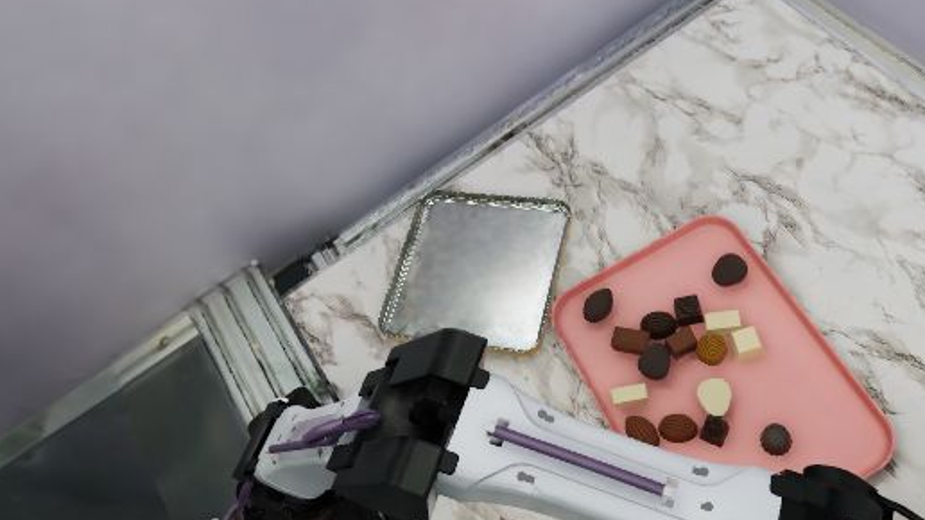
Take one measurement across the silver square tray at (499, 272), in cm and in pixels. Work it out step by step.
Actual span: about 18.8 cm
Opposite edges: (398, 259), (557, 280)
Span in the image = sqrt((557 - 398)^2 + (280 - 259)^2) = 160 px
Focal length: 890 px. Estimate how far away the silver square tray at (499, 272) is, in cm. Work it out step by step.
Depth = focal length * actual span / span in the image = 890 * 18.8 / 160 = 104.6 cm
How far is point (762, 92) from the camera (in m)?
1.04
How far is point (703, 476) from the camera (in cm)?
47.8
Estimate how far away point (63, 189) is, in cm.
84.4
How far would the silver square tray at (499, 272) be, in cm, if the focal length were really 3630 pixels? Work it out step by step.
Depth = focal length * actual span / span in the image = 3630 * 18.8 / 160 = 426.5 cm
